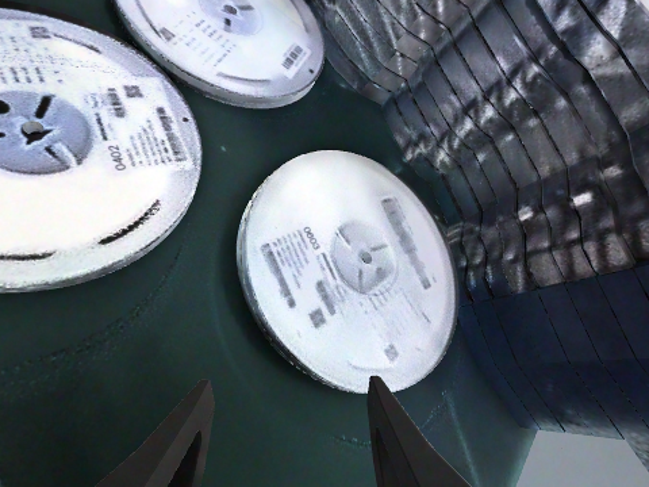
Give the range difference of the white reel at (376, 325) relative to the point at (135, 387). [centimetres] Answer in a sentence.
Along the viewing axis, the white reel at (376, 325) lies beyond the point at (135, 387) by 5.7 centimetres.
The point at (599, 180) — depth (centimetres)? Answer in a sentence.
The range from the camera to the point at (599, 180) is 21.9 centimetres.
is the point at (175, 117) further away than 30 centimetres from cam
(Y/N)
N
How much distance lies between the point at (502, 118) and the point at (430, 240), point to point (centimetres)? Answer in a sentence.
The point at (502, 118) and the point at (430, 240) sit about 10.8 centimetres from each other.
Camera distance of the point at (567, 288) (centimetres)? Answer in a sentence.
From where the picture was taken, the point at (567, 288) is about 22.4 centimetres away.
